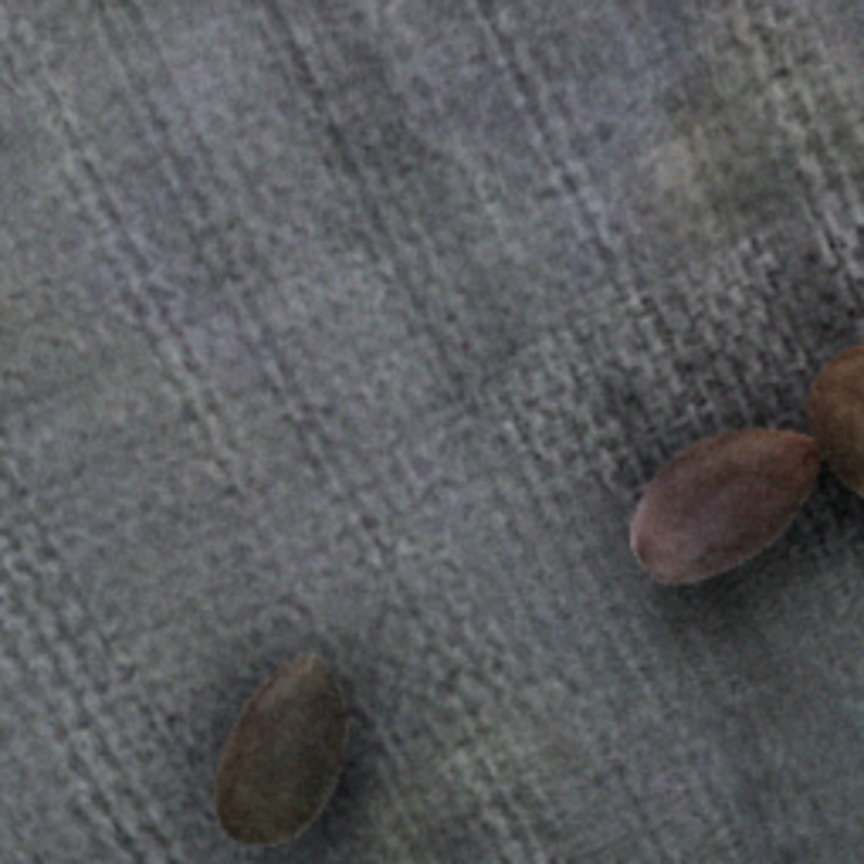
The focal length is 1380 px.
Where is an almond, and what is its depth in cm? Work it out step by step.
Position in the image: (265, 743)
Endpoints: (248, 846), (321, 663)
Size in pixels = √((321 - 248)² + (846 - 663)²) = 197 px
Physical size ≈ 1.9 cm
Depth = focal length · physical size / size in pixels = 1380 · 1.9 / 197 = 13.3 cm
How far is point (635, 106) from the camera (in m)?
0.124
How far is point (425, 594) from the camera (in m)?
0.132
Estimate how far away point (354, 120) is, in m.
0.125
